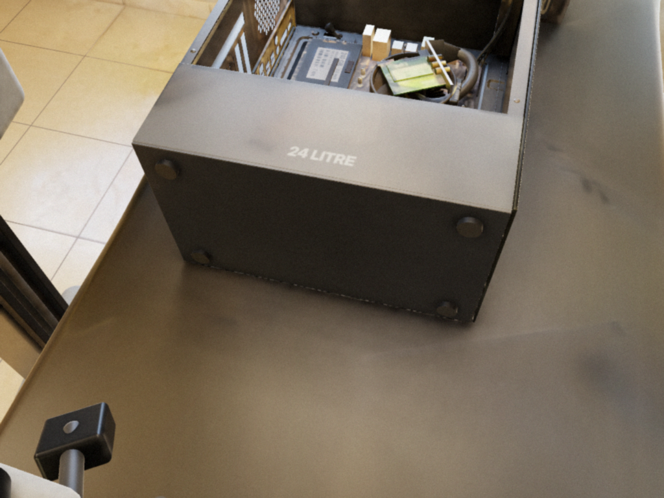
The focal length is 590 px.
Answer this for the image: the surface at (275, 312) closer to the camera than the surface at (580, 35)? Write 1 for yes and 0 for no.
1
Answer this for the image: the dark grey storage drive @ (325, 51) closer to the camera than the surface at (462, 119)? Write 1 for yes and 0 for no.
0
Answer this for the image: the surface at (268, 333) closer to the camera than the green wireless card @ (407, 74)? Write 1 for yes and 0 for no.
1
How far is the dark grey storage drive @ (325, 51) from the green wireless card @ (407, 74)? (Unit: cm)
15.7 cm.
